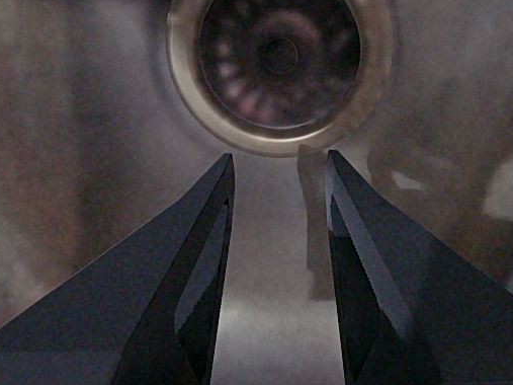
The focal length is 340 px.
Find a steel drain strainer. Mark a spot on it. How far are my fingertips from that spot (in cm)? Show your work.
Where the fingertips would meet: at (279, 166), depth ≈ 11.8 cm
Steel drain strainer: at (258, 39), depth ≈ 16.8 cm
Forward = object depth − fingertip depth = 16.8 − 11.8 = 5.0 cm
Right of the fingertips ≈ -1.3 cm
Down from the fingertips ≈ -5.9 cm
Straight-line distance = √(forward² + right² + down²) = √(5.0² + (-1.3)² + (-5.9)²) = 7.8 cm
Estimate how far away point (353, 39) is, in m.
0.159
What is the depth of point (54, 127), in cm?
16.1
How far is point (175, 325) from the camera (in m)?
0.091
